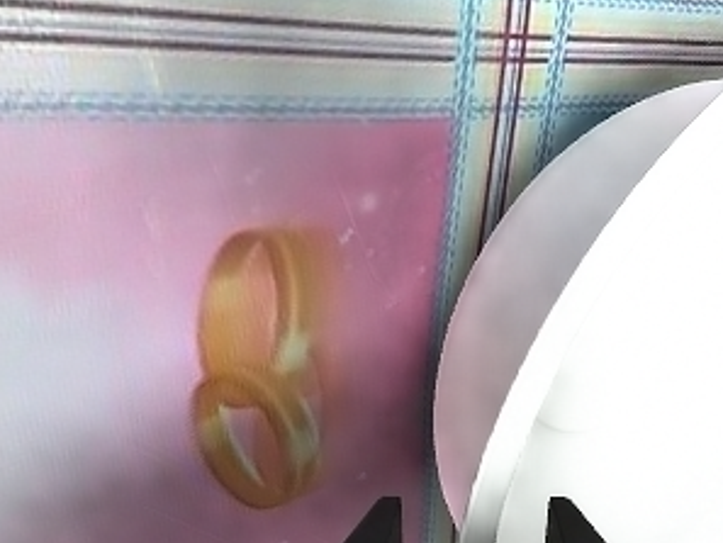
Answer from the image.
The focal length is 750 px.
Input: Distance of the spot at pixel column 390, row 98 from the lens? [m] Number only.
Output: 0.124
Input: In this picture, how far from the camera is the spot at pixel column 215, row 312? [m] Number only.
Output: 0.125
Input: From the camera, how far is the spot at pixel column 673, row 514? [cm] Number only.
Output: 18.2
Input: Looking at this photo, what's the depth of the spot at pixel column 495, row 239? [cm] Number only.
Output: 12.4
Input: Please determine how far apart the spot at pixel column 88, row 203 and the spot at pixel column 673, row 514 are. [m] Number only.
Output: 0.154
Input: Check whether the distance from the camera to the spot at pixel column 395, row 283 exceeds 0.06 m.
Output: Yes
